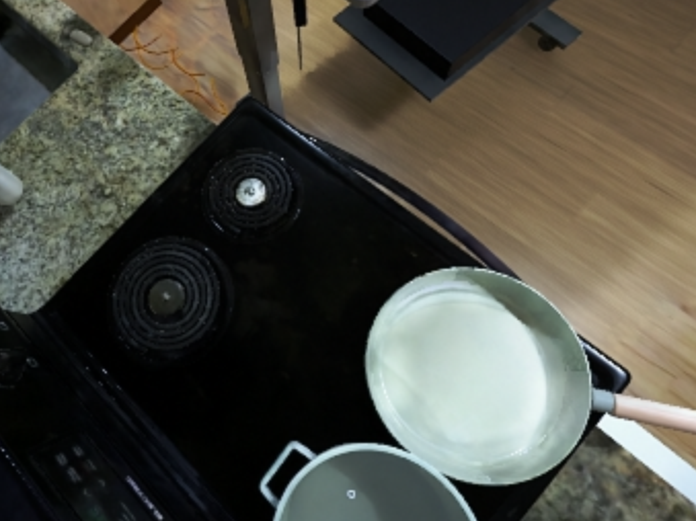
> How far into the scene is the frying pan located at (460, 380), counting from the camera?
approximately 75.6 centimetres
> is the point at (658, 481) nearer to camera compared to the point at (97, 485)
Answer yes or no.
no
> Camera distance of the point at (111, 171)?
approximately 87.9 centimetres
> Please compare the point at (118, 245) and the point at (333, 33) and say which is nearer to the camera.
the point at (118, 245)
> I'm trying to figure out how much farther back the point at (175, 58) is than the point at (208, 167). Any idea?
approximately 106.9 centimetres
